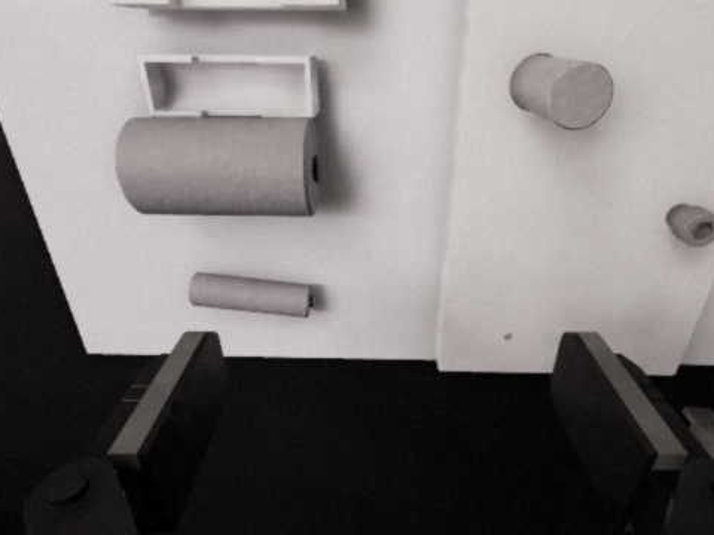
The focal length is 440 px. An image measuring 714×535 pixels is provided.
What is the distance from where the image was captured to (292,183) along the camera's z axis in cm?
13.9

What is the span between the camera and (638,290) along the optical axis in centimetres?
16.9

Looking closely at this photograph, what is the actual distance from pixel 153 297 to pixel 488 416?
17.7 centimetres

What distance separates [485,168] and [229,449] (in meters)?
0.21

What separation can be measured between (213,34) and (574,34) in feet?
0.38

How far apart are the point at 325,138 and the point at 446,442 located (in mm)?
176

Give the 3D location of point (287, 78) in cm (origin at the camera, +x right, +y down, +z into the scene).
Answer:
(-2.3, -6.5, 15.3)

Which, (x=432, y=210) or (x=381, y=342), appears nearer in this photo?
(x=432, y=210)

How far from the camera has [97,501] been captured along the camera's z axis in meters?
0.07

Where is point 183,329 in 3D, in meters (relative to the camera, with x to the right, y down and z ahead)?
(-0.080, 0.029, 0.209)

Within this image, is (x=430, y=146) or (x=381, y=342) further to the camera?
(x=381, y=342)

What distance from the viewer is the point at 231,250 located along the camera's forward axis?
0.19 metres

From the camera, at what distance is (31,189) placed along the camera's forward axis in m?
0.18

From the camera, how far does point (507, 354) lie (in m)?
0.19

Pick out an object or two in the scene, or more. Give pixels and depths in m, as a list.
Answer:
- thick grey cylinder (162, 146): 0.139 m
- thin grey cylinder (211, 286): 0.183 m
- grey peg (573, 98): 0.106 m
- small grey fastener (690, 229): 0.142 m

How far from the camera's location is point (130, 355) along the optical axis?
22.6 centimetres

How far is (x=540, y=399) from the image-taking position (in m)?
0.23

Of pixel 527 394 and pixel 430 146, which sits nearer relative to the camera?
pixel 430 146
